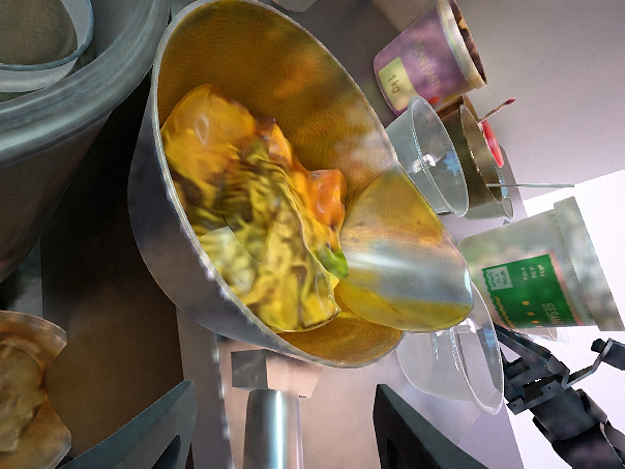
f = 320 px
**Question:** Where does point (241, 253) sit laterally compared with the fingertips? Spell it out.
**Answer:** Left by one inch.

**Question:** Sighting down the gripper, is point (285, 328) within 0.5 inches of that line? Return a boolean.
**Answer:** False

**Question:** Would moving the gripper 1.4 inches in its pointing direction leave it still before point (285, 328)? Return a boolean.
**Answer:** True

